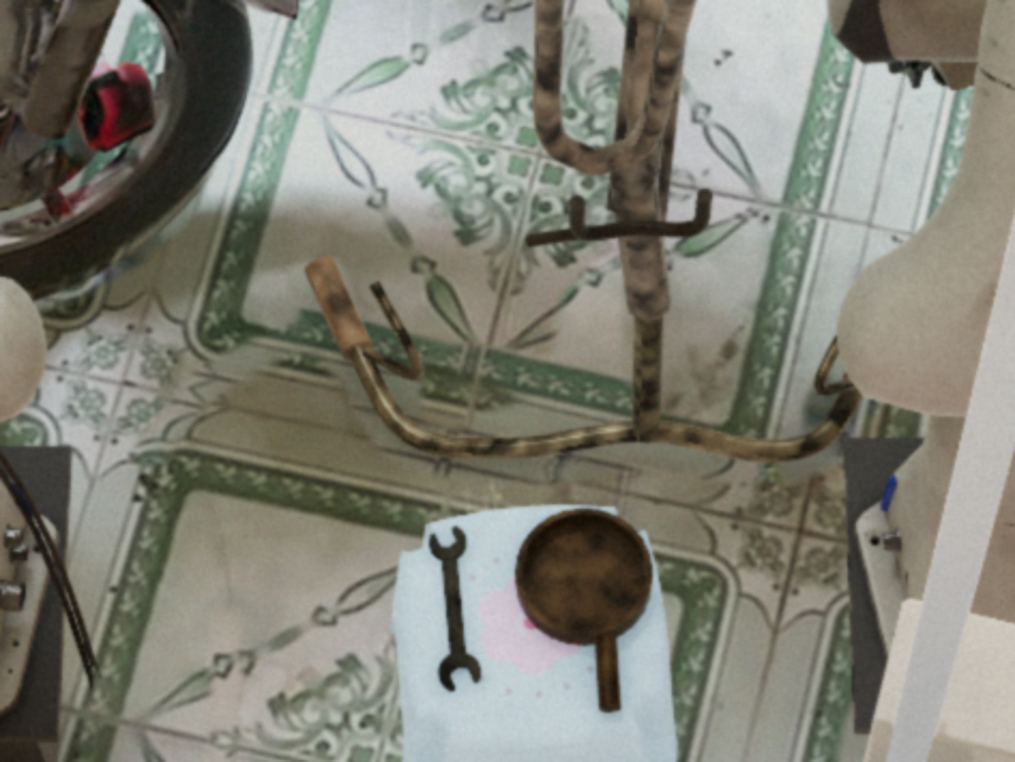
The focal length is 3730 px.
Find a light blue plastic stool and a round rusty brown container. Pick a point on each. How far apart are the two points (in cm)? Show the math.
Light blue plastic stool: pixel (483, 730), depth ≈ 294.8 cm
Round rusty brown container: pixel (571, 565), depth ≈ 299.4 cm
Gap across the image ≈ 14.8 cm
Depth gap = 299.4 - 294.8 = 4.6 cm
Distance = √(gap across the image² + depth gap²) = √(14.8² + 4.6²) = 15.5 cm
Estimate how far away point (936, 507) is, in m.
2.695
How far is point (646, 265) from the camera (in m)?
2.911
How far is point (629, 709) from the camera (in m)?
2.955
